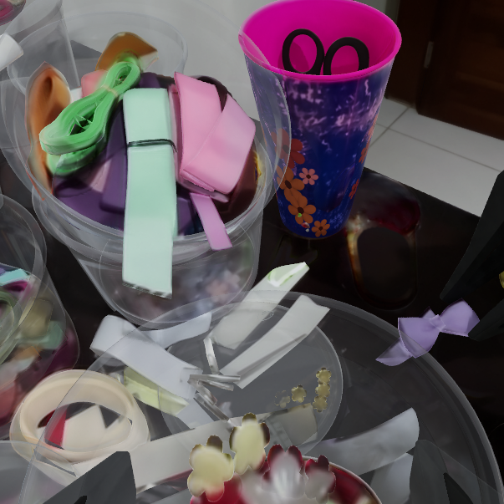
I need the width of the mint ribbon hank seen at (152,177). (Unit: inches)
Best guess: 1.0 inches.
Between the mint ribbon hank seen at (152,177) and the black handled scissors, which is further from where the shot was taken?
The black handled scissors is the more distant one.
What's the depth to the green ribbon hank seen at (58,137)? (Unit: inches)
Approximately 9.0 inches.
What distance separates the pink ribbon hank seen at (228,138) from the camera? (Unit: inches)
The depth is 10.7 inches.
